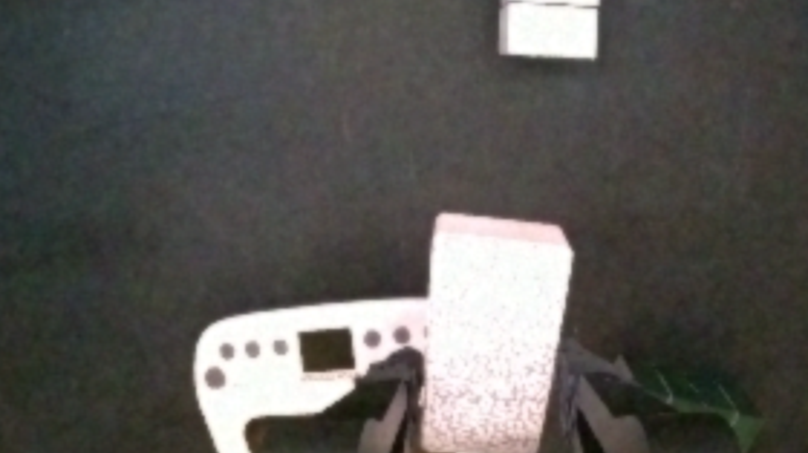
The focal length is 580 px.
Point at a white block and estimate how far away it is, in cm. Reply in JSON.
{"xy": [561, 30], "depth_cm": 21.5}
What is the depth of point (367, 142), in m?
0.268
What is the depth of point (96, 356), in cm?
31.2
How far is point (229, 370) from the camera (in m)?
0.280
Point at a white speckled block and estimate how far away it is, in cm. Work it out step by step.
Pixel: (497, 261)
Opposite edges: (427, 331), (556, 341)
Size in the image = sqrt((556 - 427)**2 + (341 - 331)**2) = 129 px
Physical size ~ 3.6 cm
Depth = focal length * physical size / size in the image = 580 * 3.6 / 129 = 16.2 cm
